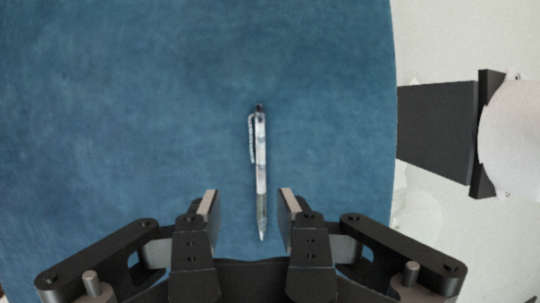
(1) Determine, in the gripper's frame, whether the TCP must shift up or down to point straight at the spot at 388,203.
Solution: down
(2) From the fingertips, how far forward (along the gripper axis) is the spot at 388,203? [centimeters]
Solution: 12.3 cm
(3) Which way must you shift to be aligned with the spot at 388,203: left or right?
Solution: right
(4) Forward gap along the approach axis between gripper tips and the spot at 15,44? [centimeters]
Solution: 12.9 cm
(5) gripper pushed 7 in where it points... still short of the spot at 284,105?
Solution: no
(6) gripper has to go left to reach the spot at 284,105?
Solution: no
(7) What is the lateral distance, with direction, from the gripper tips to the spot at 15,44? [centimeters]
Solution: left: 29.9 cm
